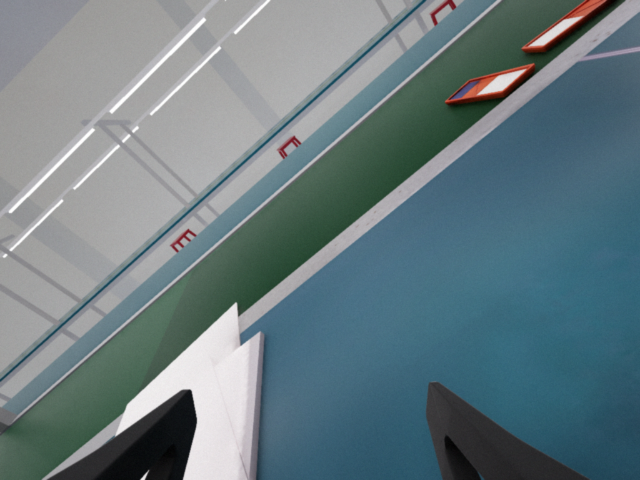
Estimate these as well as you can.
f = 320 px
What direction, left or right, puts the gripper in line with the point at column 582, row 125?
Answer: right
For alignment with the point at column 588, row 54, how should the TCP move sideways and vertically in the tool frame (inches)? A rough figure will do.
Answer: right: 11, then up: 6
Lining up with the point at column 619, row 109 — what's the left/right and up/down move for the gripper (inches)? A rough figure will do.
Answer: right: 9, then up: 4
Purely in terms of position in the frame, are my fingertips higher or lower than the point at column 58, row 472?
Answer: higher
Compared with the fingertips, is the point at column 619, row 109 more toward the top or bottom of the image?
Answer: top
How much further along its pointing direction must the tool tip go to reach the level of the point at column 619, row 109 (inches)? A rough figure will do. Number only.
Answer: 7
